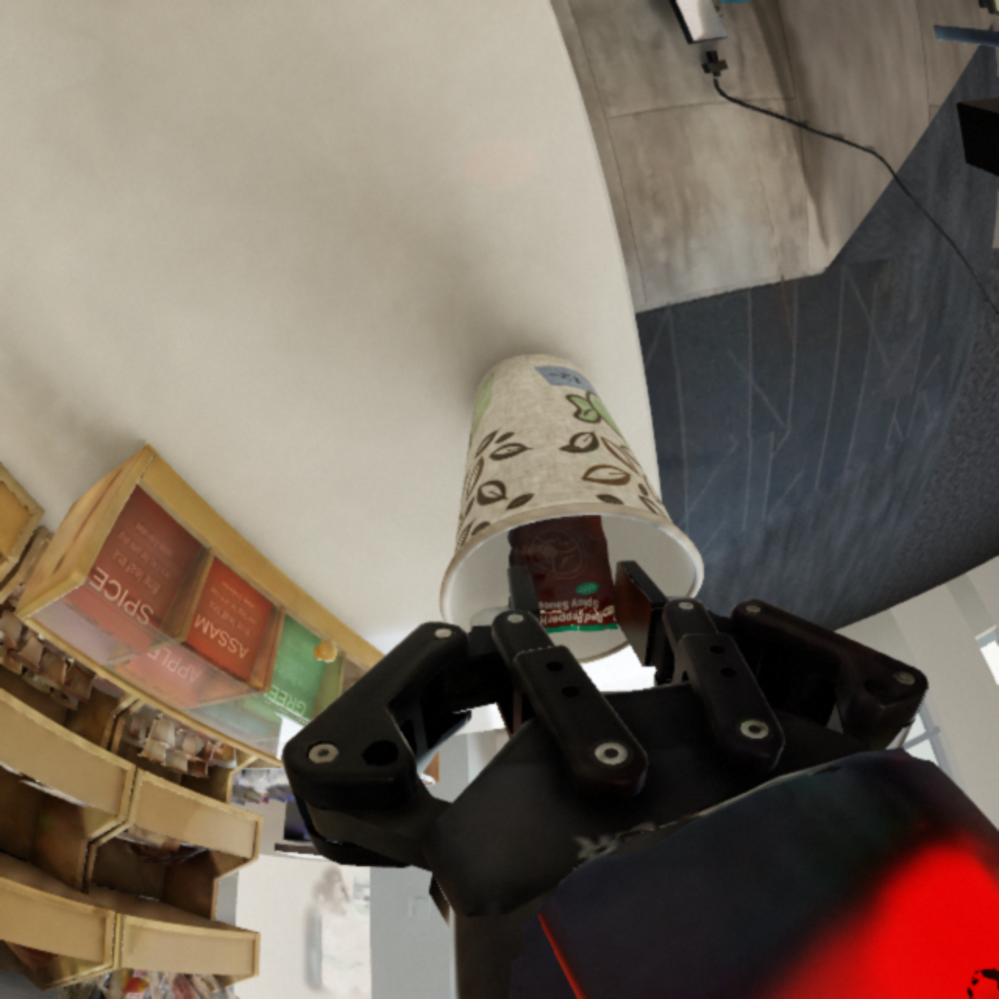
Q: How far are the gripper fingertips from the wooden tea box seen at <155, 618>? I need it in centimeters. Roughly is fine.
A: 21 cm.
